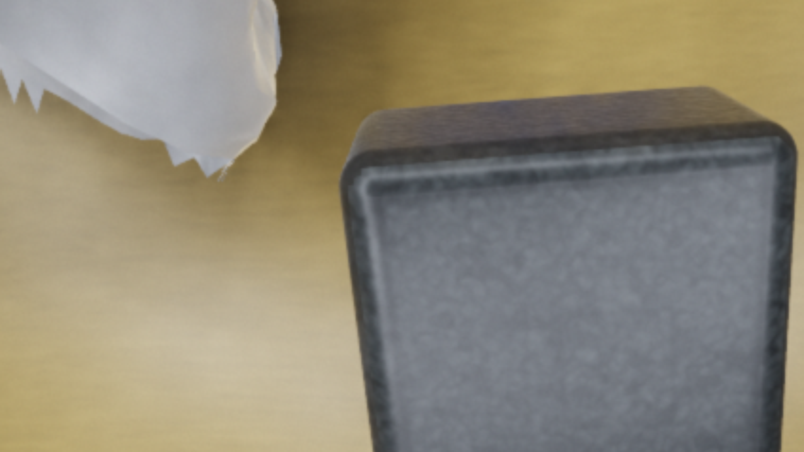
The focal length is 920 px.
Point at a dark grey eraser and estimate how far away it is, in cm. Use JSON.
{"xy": [608, 443], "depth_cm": 10.8}
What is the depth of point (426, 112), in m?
0.115
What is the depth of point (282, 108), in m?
0.210
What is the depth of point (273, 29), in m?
0.166
